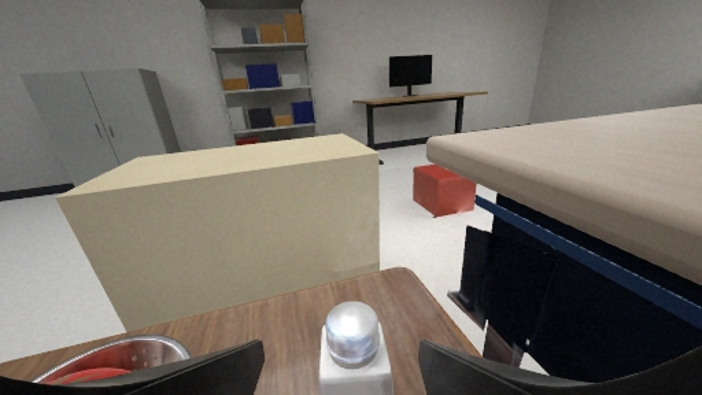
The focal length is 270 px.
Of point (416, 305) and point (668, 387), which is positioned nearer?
point (668, 387)

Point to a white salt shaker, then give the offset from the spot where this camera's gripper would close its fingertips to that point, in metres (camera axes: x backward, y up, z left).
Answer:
(361, 335), offset (0.006, 0.009, -0.008)

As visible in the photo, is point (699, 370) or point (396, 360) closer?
point (699, 370)

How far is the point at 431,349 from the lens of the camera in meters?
0.096

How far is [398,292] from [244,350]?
16.0cm

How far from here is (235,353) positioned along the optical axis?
8.7 centimetres

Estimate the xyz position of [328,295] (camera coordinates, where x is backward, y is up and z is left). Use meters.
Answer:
(-0.233, -0.086, 0.020)

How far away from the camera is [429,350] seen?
0.321 ft

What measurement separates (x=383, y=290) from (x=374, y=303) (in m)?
0.018

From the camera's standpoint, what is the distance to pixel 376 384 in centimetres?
11.1

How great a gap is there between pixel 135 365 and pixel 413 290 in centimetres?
19.8

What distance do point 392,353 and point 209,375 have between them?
13.8 cm

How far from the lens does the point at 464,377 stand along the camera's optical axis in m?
0.071

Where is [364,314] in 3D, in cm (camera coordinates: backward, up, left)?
(-11.5, -5.1, -0.6)

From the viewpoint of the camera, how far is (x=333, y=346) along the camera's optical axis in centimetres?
11.1

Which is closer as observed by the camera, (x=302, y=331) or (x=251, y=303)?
(x=302, y=331)

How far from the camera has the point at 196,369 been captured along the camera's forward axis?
0.219 ft

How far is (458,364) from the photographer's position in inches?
2.92
